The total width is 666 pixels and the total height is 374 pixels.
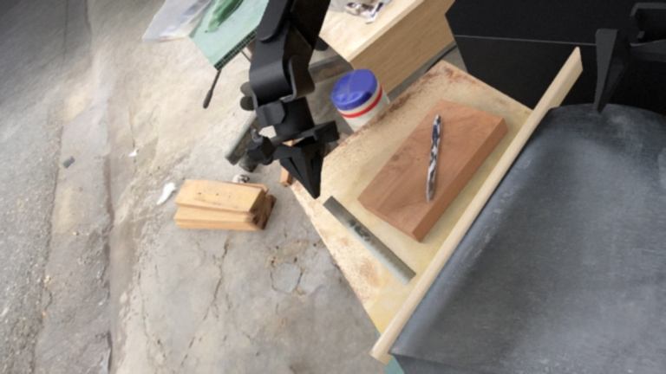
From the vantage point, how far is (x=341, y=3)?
131.1cm

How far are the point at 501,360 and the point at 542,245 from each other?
0.127 m

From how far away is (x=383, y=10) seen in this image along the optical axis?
121.9cm

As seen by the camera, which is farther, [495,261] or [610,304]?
[495,261]

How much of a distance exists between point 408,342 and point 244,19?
921 mm

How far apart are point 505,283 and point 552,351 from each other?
0.250 ft

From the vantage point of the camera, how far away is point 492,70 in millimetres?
935

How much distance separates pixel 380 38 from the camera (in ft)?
3.925

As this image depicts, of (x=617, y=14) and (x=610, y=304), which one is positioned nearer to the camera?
(x=610, y=304)

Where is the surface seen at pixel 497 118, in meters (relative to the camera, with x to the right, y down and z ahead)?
(0.213, -0.089, 0.575)

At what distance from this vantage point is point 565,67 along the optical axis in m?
0.554

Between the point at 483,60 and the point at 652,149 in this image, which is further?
the point at 483,60

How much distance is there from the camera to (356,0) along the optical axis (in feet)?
4.139

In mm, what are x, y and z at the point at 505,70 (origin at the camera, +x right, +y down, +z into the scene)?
(353, -239, 911)

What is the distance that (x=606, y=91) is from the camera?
0.463 meters

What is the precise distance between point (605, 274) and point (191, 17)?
48.89 inches

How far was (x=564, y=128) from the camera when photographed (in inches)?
20.62
